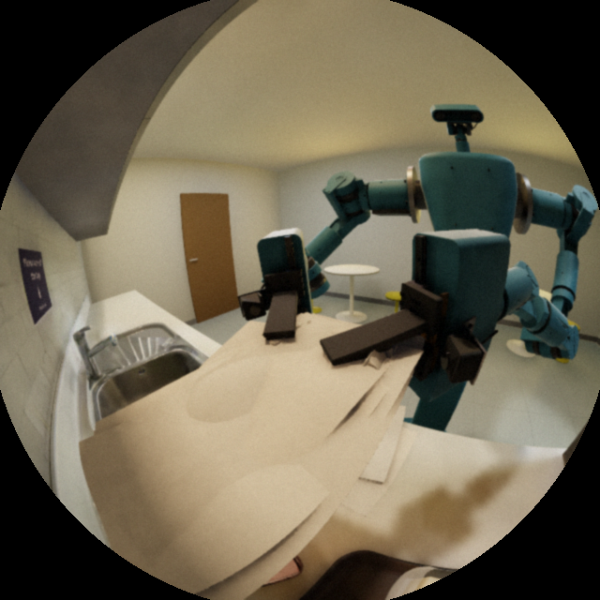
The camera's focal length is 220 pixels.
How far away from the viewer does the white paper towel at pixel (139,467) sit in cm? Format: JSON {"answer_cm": 6.3}
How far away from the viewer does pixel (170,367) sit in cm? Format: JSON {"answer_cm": 73.4}
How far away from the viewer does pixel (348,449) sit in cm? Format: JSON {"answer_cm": 7.3}
